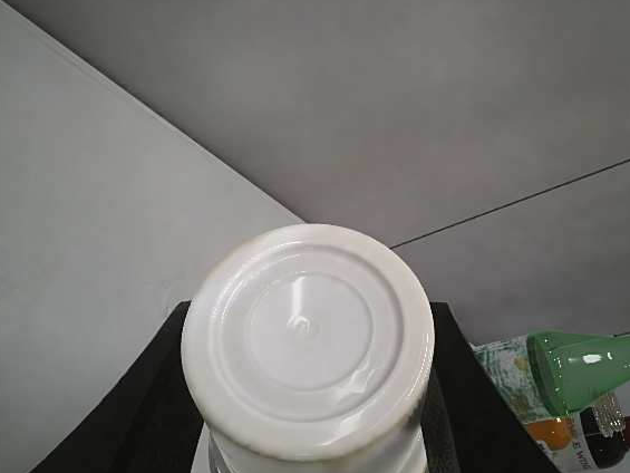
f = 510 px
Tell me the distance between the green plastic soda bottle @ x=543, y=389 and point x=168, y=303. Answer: 254 mm
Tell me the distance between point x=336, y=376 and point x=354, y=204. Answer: 375 mm
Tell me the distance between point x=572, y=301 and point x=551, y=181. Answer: 268 mm
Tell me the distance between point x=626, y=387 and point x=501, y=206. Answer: 415 mm
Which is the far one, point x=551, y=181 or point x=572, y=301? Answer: point x=572, y=301
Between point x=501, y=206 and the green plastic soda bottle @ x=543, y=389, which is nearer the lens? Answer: the green plastic soda bottle @ x=543, y=389
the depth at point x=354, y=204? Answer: 462 mm
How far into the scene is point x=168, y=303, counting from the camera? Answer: 319 mm
